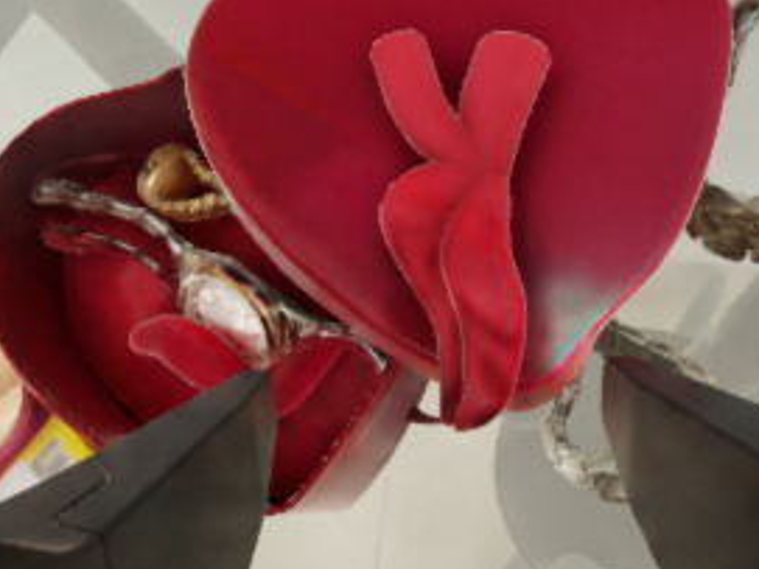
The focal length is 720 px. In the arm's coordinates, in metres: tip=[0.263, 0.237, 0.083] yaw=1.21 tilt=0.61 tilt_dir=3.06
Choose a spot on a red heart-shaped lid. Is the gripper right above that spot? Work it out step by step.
Red heart-shaped lid: pixel (505, 175)
Spot straight below the gripper: (463, 411)
Gap right in the image: about 0.012 m
Gap up in the image: about 0.048 m
Image right, in the arm's axes = (cos(yaw), sin(yaw)) = (cos(1.21), sin(1.21)) = (0.353, 0.936)
Image up, in the arm's axes = (-sin(yaw), cos(yaw)) = (-0.936, 0.353)
Move = gap right * image right + gap up * image up = 0.012 * (0.353, 0.936) + 0.048 * (-0.936, 0.353) = (-0.041, 0.028) m
Goal = tip + move = (0.263, 0.237) + (-0.041, 0.028) = (0.222, 0.265) m
Length of the move = sqrt((-0.041)^2 + 0.028^2) = 0.050 m
Lined up (within 0.02 m)? 0.050 >= 0.02, so no
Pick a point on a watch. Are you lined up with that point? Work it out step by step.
Watch: pixel (203, 278)
Spot straight below the gripper: (463, 411)
Gap right in the image: about -0.071 m
Gap up in the image: about 0.040 m
Image right, in the arm's axes = (cos(yaw), sin(yaw)) = (cos(1.21), sin(1.21)) = (0.353, 0.936)
Image up, in the arm's axes = (-sin(yaw), cos(yaw)) = (-0.936, 0.353)
Move = gap right * image right + gap up * image up = -0.071 * (0.353, 0.936) + 0.040 * (-0.936, 0.353) = (-0.063, -0.052) m
Goal = tip + move = (0.263, 0.237) + (-0.063, -0.052) = (0.200, 0.185) m
Length of the move = sqrt((-0.063)^2 + (-0.052)^2) = 0.082 m
Lined up (within 0.02 m)? 0.082 >= 0.02, so no
